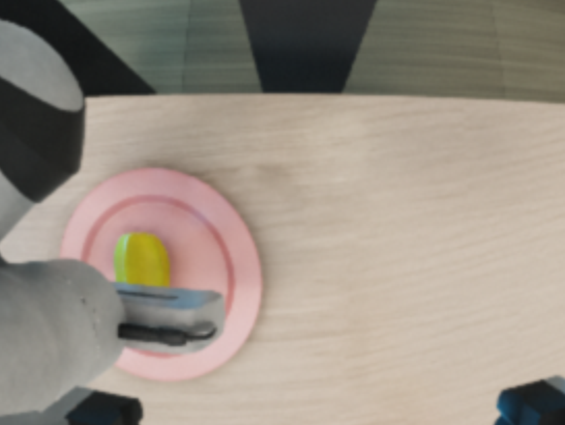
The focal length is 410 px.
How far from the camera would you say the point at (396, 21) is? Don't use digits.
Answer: One thousand one hundred fourteen millimetres
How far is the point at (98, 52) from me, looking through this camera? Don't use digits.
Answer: Seven hundred forty-six millimetres
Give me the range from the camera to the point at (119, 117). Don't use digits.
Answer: Four hundred fifty-three millimetres
